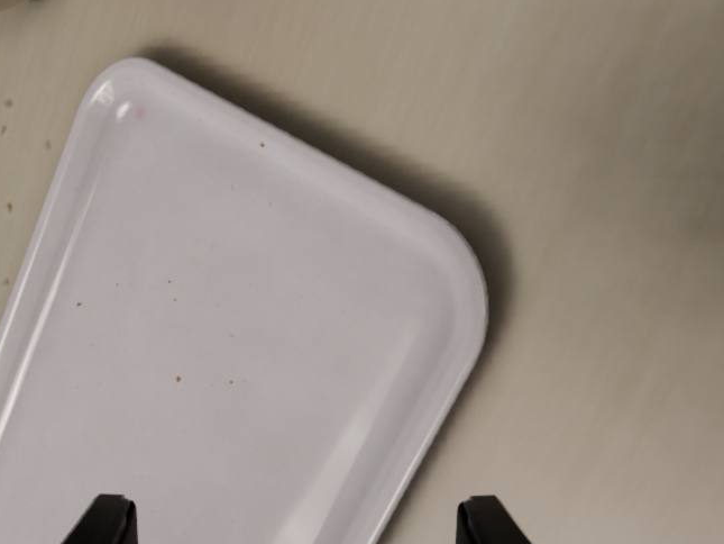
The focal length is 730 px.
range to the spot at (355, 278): 24 centimeters
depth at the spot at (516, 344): 21 centimeters
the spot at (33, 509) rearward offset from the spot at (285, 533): 7 centimeters
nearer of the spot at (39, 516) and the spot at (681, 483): The spot at (681, 483)
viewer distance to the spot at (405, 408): 22 centimeters
